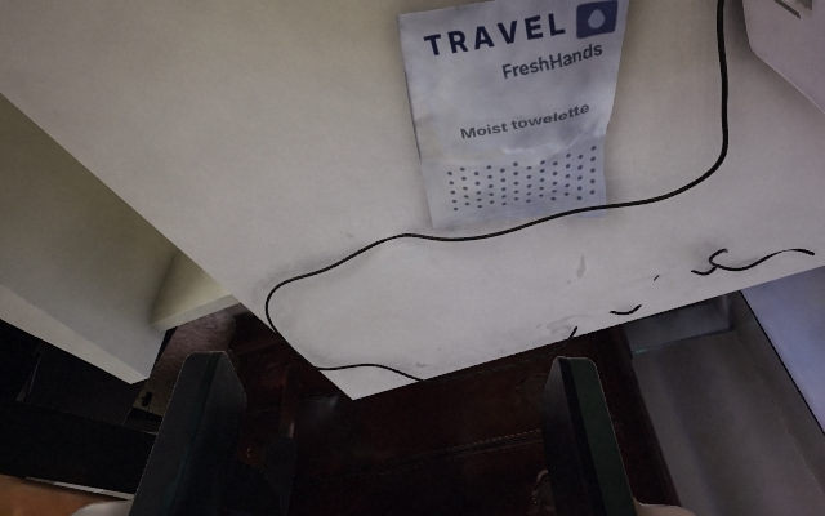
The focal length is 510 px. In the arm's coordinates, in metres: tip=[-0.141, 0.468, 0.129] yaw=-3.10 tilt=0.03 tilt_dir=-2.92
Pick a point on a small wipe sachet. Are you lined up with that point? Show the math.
Small wipe sachet: pixel (477, 78)
Spot straight below the gripper: (394, 153)
Offset right in the image ≈ 0.024 m
Offset up in the image ≈ 0.028 m
Image right, in the arm's axes = (cos(yaw), sin(yaw)) = (cos(-3.10), sin(-3.10)) = (-0.999, -0.042)
Image up, in the arm's axes = (-sin(yaw), cos(yaw)) = (0.042, -0.999)
Move = offset right × image right + offset up × image up = 0.024 × (-0.999, -0.042) + 0.028 × (0.042, -0.999) = (-0.023, -0.029) m
Target = tip + move = (-0.141, 0.468) + (-0.023, -0.029) = (-0.164, 0.439) m
Length of the move = √((-0.023)² + (-0.029)²) = 0.037 m
Lined up (within 0.02 m)? 0.037 ≥ 0.02, so no
